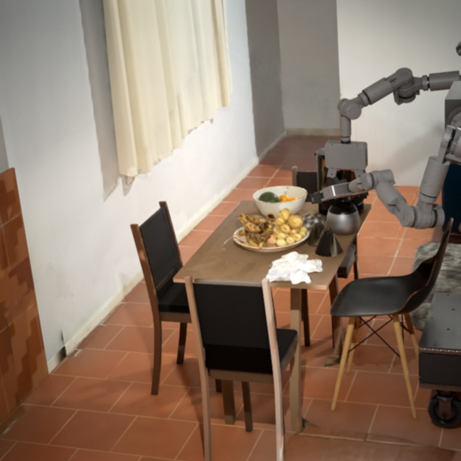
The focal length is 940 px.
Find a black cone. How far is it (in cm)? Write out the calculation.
Location: (332, 249)
Edge pixels: (315, 251), (337, 238)
Size in pixels = sqrt((337 - 315)^2 + (251 - 238)^2) = 26 px
True size: about 10.7 cm
Depth = focal length * true size / size in pixels = 940 * 10.7 / 26 = 386.8 cm
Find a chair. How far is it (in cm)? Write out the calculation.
Location: (227, 322)
Edge pixels: (199, 371), (289, 361)
Size in pixels = sqrt((289 - 199)^2 + (371 - 361)^2) = 91 px
True size: about 35.4 cm
Depth = focal length * true size / size in pixels = 940 * 35.4 / 91 = 365.7 cm
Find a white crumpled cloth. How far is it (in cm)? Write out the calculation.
Location: (286, 266)
Edge pixels: (272, 265), (322, 270)
Size in pixels = sqrt((322 - 272)^2 + (270 - 265)^2) = 50 px
True size: about 20.7 cm
Depth = focal length * true size / size in pixels = 940 * 20.7 / 50 = 389.2 cm
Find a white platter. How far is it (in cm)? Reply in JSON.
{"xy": [243, 242], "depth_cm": 398.3}
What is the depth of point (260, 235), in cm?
378.8
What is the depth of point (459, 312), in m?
3.90
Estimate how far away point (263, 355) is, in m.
3.51
